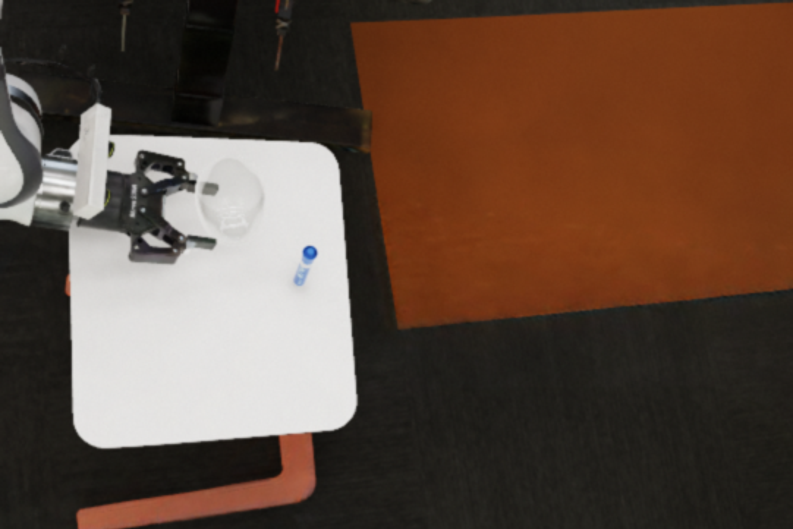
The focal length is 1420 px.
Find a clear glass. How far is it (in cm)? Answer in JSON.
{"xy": [238, 223], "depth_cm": 171.1}
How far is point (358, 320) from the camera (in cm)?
254.4
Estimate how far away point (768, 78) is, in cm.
288.1
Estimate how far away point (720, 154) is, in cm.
280.9
